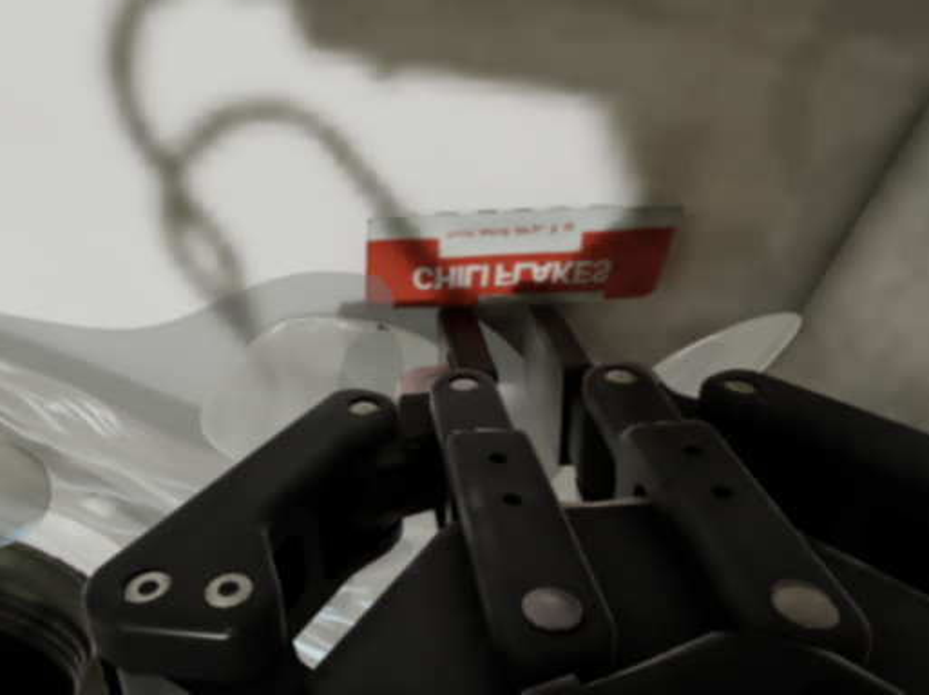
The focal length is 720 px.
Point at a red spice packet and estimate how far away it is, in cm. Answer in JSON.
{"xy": [582, 259], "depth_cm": 15.6}
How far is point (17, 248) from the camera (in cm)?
15.7
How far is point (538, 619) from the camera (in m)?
0.071
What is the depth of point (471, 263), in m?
0.156
